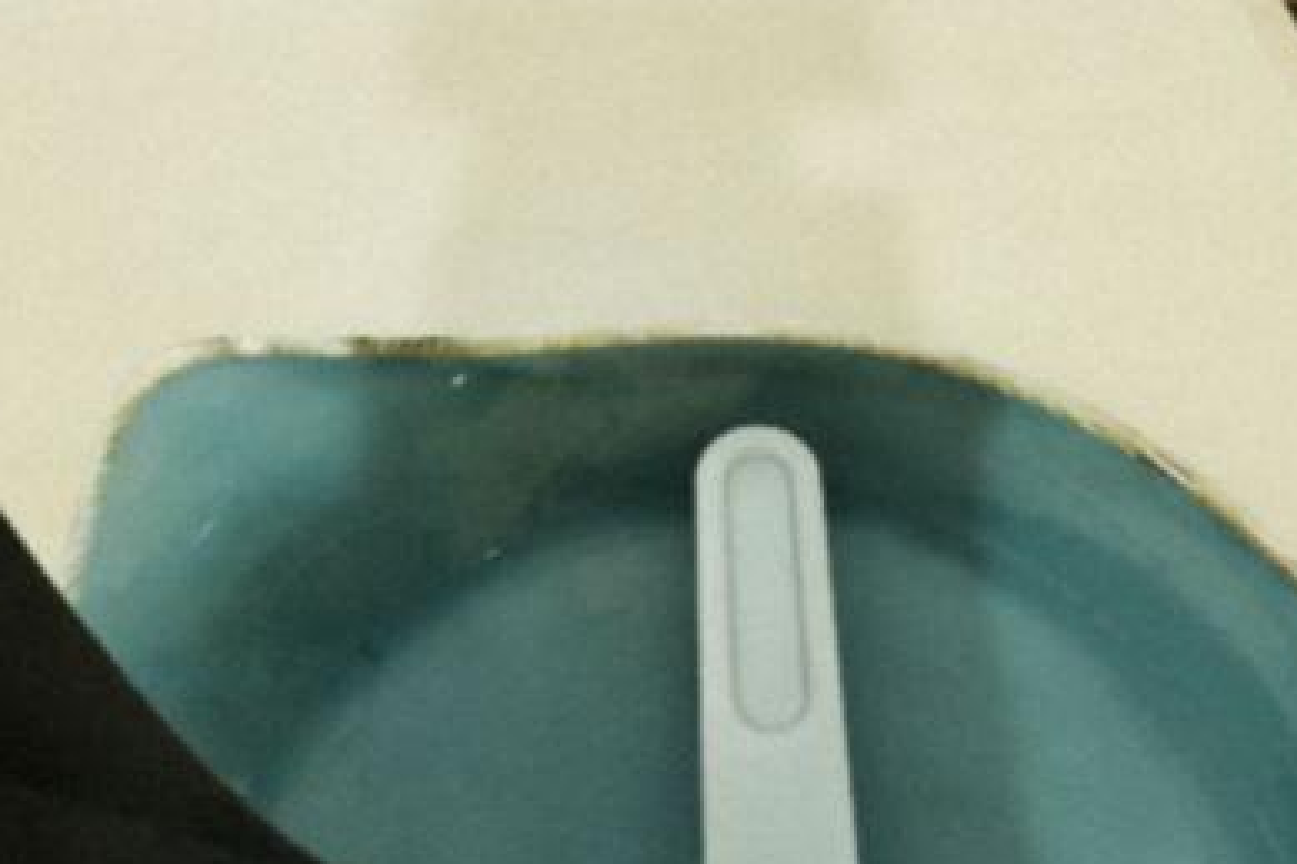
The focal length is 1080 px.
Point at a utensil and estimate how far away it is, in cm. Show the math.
Location: (758, 742)
Edge pixels: (704, 843), (856, 839)
Size in the image = √((856 - 704)² + (843 - 839)²) = 152 px
Real size ≈ 1.9 cm
Depth = focal length × real size / size in the image = 1080 × 1.9 / 152 = 13.5 cm
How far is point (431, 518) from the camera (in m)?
0.159
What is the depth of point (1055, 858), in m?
0.148
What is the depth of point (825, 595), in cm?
15.0
